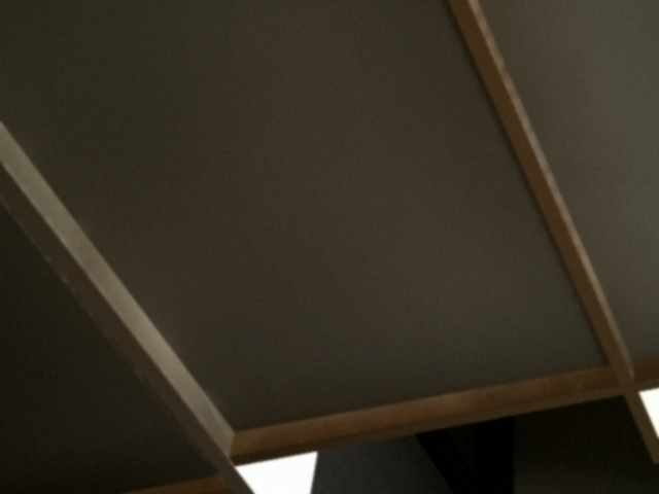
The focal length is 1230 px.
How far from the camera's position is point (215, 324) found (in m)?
0.756

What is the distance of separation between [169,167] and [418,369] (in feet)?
0.665

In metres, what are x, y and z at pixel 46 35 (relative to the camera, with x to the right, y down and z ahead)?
(-0.143, -0.107, 0.626)

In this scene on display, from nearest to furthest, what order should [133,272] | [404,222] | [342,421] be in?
1. [404,222]
2. [133,272]
3. [342,421]

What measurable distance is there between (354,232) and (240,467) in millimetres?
219

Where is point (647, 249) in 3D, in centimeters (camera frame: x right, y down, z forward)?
(17.0, 0.1, 66.3)

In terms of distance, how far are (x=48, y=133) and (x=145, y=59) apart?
8.0 cm

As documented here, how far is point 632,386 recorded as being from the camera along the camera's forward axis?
2.343 ft

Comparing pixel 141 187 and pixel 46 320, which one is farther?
pixel 46 320

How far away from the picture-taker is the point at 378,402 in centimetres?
78.4

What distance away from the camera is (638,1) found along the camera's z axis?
0.563 metres

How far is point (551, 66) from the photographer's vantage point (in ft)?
1.945

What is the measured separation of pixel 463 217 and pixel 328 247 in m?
0.080

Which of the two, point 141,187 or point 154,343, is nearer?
point 141,187

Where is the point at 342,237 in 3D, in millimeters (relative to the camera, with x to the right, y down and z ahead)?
(7, -5, 691)

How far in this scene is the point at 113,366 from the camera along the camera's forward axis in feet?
2.483

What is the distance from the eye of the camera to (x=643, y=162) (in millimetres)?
624

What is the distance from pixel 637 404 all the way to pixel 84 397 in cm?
34.0

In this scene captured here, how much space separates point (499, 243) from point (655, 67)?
0.452 ft

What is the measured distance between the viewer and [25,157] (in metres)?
0.681

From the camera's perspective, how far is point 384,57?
23.87 inches

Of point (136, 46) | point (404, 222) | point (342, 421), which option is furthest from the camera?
point (342, 421)

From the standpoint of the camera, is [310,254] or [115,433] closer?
[310,254]
